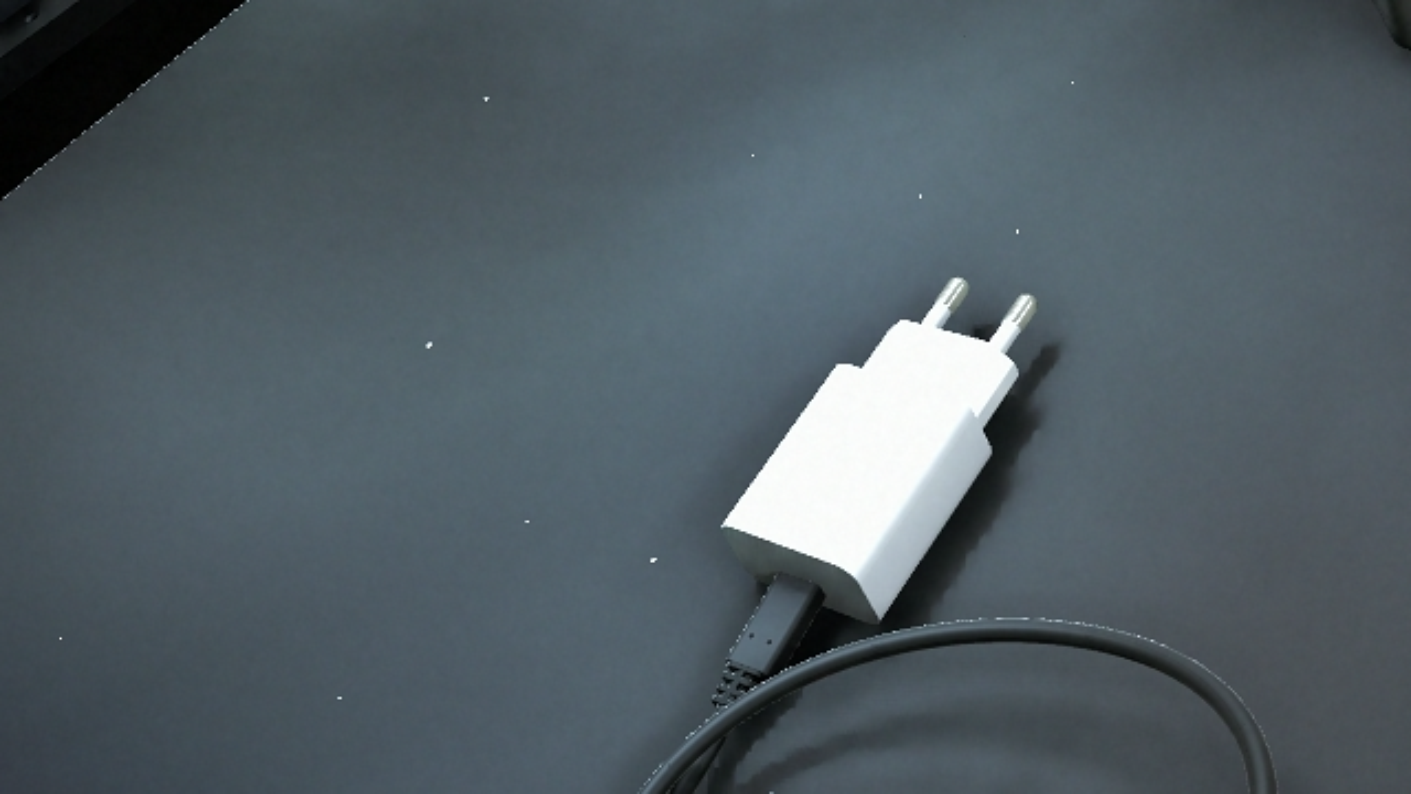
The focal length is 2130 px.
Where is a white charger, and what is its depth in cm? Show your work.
Pixel: (920, 431)
Opposite edges: (821, 388), (969, 487)
Apparent span = √((969 − 821)² + (487 − 388)²) = 178 px
True span ≈ 4.0 cm
Distance from the camera = focal length × true span / apparent span = 2130 × 4.0 / 178 = 47.9 cm
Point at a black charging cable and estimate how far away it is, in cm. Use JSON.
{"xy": [759, 687], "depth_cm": 43.2}
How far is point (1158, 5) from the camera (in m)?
0.548
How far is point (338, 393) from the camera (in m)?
0.575
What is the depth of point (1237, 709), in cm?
35.9
